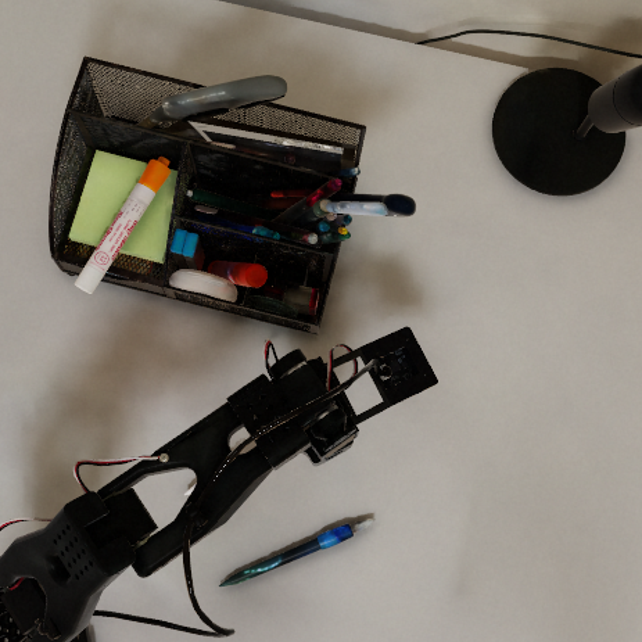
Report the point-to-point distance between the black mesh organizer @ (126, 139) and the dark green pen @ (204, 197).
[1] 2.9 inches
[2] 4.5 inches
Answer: 1
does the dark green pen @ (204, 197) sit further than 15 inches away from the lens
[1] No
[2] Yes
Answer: 2
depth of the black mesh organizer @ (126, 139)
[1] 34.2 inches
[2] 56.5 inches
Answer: 1
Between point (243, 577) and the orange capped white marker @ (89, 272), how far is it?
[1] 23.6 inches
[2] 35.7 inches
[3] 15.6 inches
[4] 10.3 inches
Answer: 4
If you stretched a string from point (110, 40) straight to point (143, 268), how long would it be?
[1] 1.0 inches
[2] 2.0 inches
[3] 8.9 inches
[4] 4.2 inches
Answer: 3
